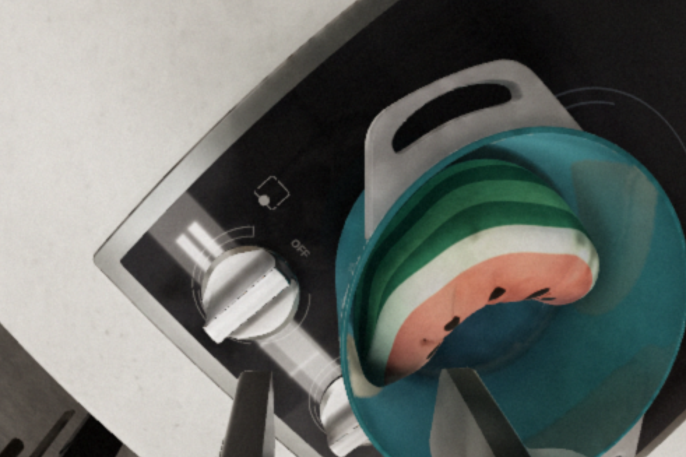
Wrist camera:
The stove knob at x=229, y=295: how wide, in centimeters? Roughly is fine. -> about 4cm
